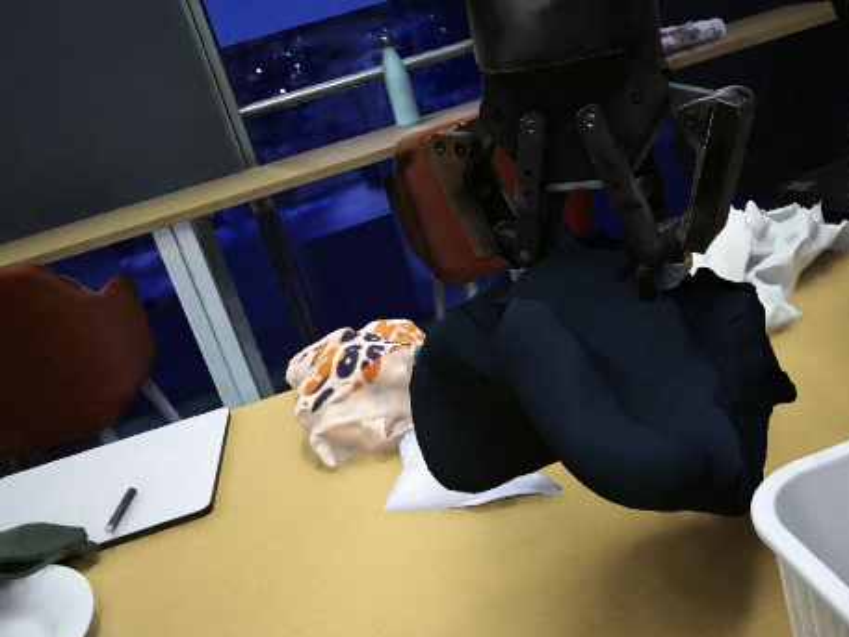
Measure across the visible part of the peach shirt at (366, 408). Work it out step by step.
Actual span ≈ 10.6 cm
Edge pixels: (349, 328), (377, 454)
Span in pixels = √((377 - 349)² + (454 - 328)²) = 129 px
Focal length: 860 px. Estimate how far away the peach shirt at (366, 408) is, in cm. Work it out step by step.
Depth = focal length · actual span / span in pixels = 860 · 10.6 / 129 = 70.7 cm
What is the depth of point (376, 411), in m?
0.678
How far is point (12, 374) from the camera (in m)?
1.957
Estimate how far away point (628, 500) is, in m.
0.307
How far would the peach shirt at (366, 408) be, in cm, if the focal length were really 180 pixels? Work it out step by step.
Depth = focal length · actual span / span in pixels = 180 · 10.6 / 129 = 14.8 cm
